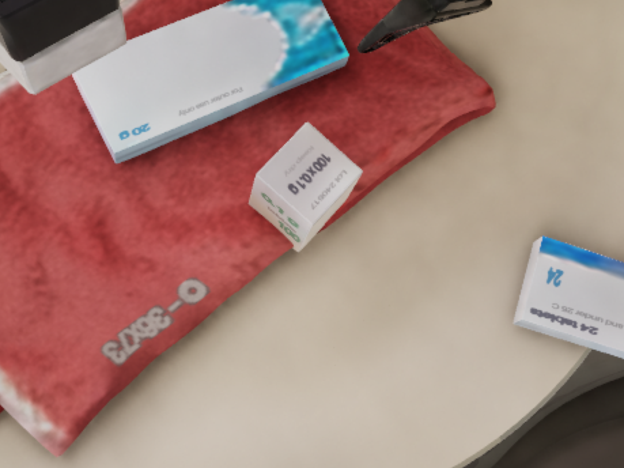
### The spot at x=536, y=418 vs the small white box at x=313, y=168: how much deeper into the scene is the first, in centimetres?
43.7 centimeters

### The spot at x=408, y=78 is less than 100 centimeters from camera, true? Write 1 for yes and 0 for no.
1

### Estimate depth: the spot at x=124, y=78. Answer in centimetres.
68.6 centimeters

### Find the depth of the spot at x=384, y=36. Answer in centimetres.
63.9 centimeters

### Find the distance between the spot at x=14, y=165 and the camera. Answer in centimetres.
68.5 centimeters

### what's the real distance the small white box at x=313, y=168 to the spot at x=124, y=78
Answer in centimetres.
13.3 centimeters

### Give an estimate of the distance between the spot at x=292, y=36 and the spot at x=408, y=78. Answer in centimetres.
7.7 centimeters

